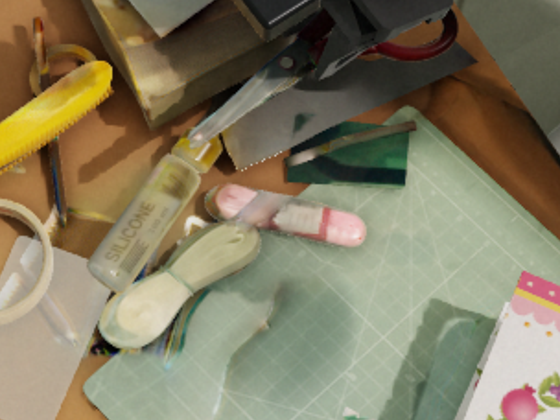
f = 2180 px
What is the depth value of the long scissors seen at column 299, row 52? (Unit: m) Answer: 1.43 metres.
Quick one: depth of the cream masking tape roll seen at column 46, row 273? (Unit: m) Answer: 1.44 metres.
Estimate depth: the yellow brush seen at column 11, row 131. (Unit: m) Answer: 1.46 metres.
